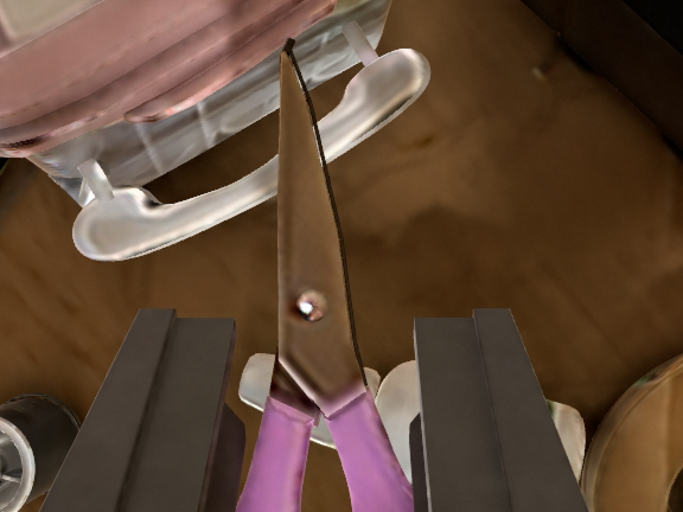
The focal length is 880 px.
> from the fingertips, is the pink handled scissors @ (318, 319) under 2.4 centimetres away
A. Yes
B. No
A
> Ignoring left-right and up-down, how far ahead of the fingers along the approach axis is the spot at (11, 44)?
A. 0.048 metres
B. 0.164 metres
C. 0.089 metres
A
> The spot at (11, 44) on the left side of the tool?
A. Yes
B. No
A
